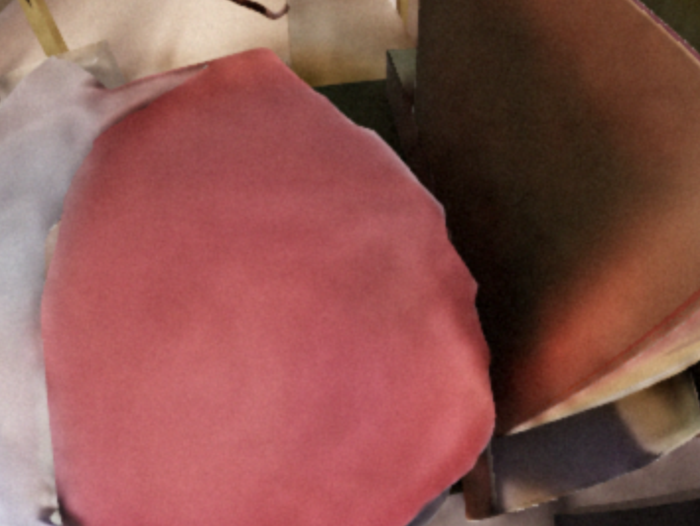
please estimate depth for pixel (249, 426)
Tell me briefly.
Answer: Pixel (249, 426) appears at a camera distance of 0.116 metres.
From the viewpoint of this shot, is pixel (150, 383) under 0.2 metres away?
Answer: yes
Find out if pixel (269, 180) is farther than 0.06 metres from the camera
Answer: yes
Let me know the depth of pixel (306, 379). Tell me briefly.
Answer: Pixel (306, 379) sits 0.117 metres from the camera.
